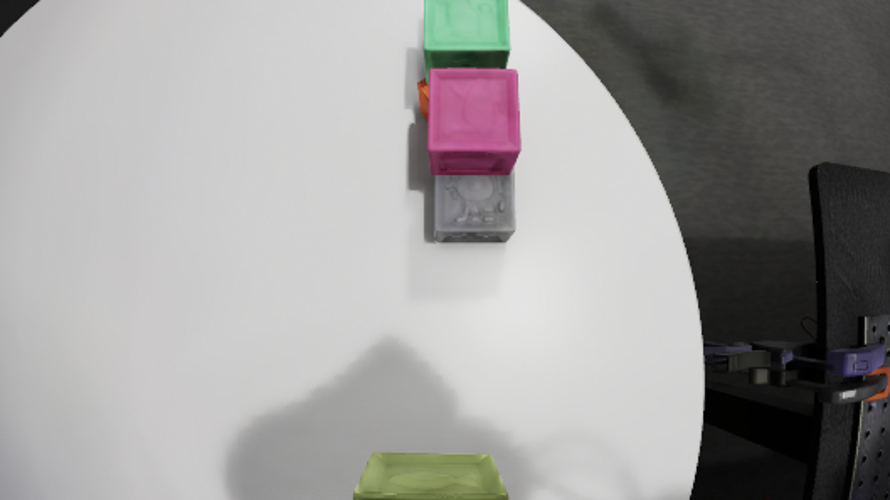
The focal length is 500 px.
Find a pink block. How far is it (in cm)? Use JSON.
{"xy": [475, 100], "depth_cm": 28.2}
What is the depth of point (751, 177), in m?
1.158
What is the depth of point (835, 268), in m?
0.368
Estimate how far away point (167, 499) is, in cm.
36.8
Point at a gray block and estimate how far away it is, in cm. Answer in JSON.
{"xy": [463, 197], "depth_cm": 33.4}
